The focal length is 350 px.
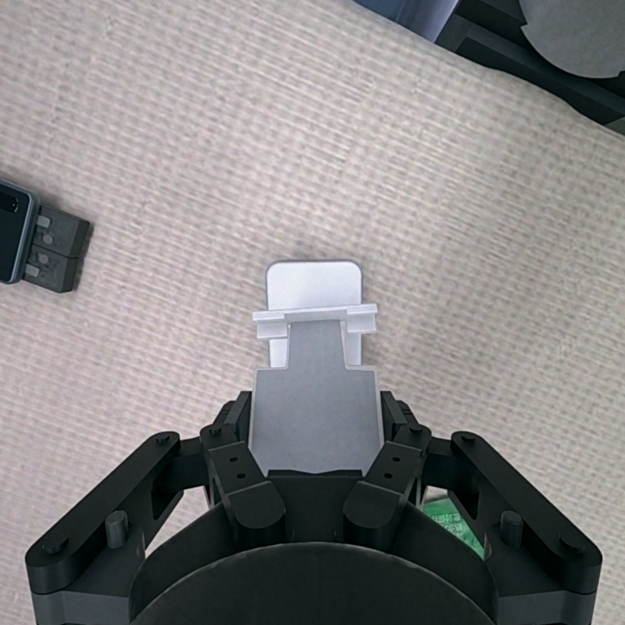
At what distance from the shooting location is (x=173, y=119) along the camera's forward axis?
267mm

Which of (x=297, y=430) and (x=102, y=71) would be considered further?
(x=102, y=71)

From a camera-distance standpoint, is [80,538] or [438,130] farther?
[438,130]

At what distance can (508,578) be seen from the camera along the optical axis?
0.272ft

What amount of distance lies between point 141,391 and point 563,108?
41.4 centimetres

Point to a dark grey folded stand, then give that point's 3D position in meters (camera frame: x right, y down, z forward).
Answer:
[55,235], at (-0.196, -0.059, 0.268)

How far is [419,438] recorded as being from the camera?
13.0 cm

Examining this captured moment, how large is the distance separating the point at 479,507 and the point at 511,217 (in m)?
0.242

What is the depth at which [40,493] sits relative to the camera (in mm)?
326

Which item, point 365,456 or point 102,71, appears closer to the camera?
point 365,456

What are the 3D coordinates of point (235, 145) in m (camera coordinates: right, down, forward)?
(-0.060, -0.129, 0.270)

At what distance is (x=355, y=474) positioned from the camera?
0.370ft

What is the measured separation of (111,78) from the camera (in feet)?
0.862

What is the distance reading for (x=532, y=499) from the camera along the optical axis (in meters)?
0.098

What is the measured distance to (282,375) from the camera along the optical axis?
175 mm

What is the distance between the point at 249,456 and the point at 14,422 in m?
0.321

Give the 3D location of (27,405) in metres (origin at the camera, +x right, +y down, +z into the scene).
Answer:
(-0.251, 0.082, 0.310)

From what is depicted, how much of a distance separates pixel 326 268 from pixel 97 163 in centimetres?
20.0
